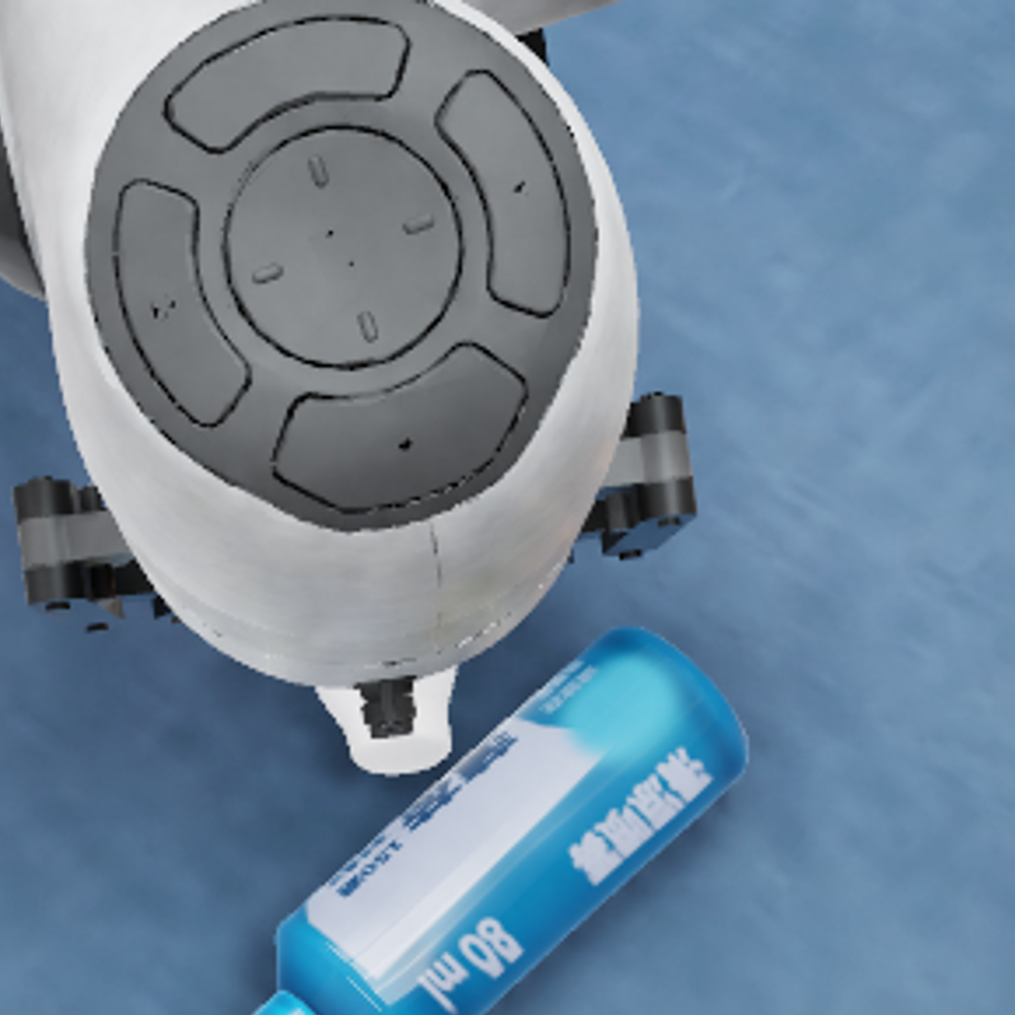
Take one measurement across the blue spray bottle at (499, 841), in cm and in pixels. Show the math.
Actual size ≈ 4.4 cm
Edges: (441, 777), (576, 925)
Size in the image = √((576 - 441)² + (925 - 777)²) = 200 px
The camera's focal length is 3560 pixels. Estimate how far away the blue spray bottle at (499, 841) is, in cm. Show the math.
Depth = focal length · actual size / size in the image = 3560 · 4.4 / 200 = 78.3 cm
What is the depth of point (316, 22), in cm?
47.0
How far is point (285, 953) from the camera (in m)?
0.765
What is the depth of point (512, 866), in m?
0.760
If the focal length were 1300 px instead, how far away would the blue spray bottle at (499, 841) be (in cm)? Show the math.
Depth = focal length · actual size / size in the image = 1300 · 4.4 / 200 = 28.6 cm
